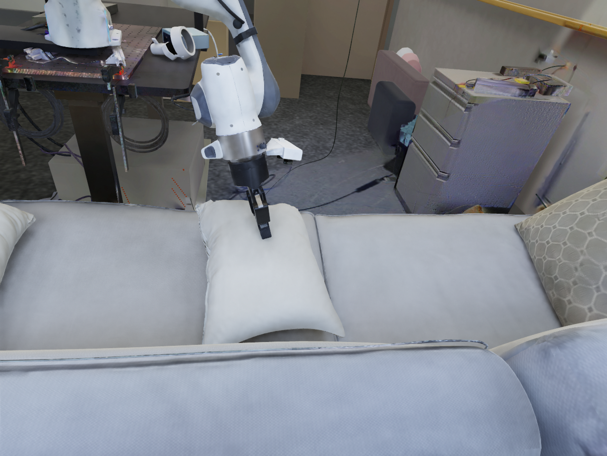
<question>Looking at this photo, what's the depth of the purple-grey box @ column 510, row 87?</question>
<answer>1.479 m</answer>
<question>Is the filing cabinet drawer @ column 411, row 175 nearer the camera than pixel column 462, row 106 is?</question>
<answer>No</answer>
<question>What's farther from the viewpoint: pixel column 529, row 244 or pixel column 249, row 135?</question>
<answer>Pixel column 529, row 244</answer>
<question>Depth estimate for pixel column 372, row 359, please.</question>
<answer>0.294 m</answer>
<question>Which of the two, pixel column 27, row 31 or pixel column 96, row 370, is further from the camera?</question>
<answer>Pixel column 27, row 31</answer>
<question>What is the depth value of pixel column 171, row 416?</question>
<answer>0.249 m</answer>
<question>Estimate, in the real 3D scene, the distance from the purple-grey box @ column 510, row 87 to pixel column 249, row 135.</question>
<answer>1.238 m</answer>
<question>How far do you reckon pixel column 171, row 416 is from the filing cabinet drawer @ column 411, row 175?</question>
<answer>1.847 m</answer>
